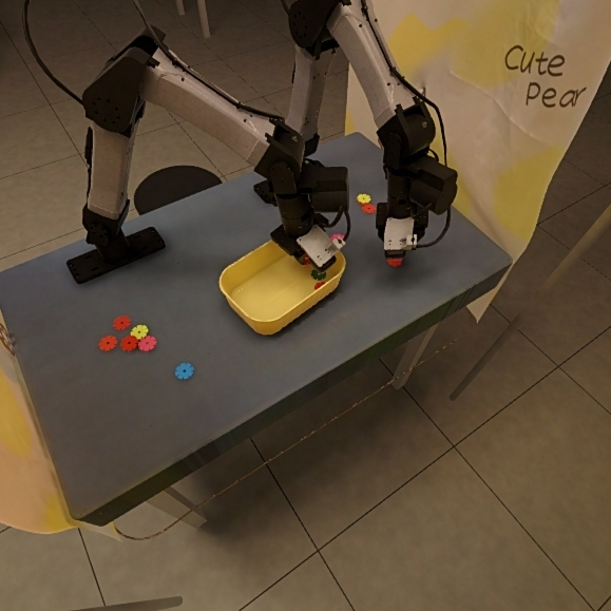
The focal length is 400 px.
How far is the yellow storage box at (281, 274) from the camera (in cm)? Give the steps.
True size ≈ 16.5 cm
Edge pixels: (261, 246), (307, 309)
Size in pixels = √((307 - 261)² + (309 - 246)²) = 78 px
Distance from the camera = focal length · true size / size in pixels = 400 · 16.5 / 78 = 84.6 cm
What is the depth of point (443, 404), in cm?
152.4
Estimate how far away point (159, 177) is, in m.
1.449
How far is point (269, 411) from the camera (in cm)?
71.9
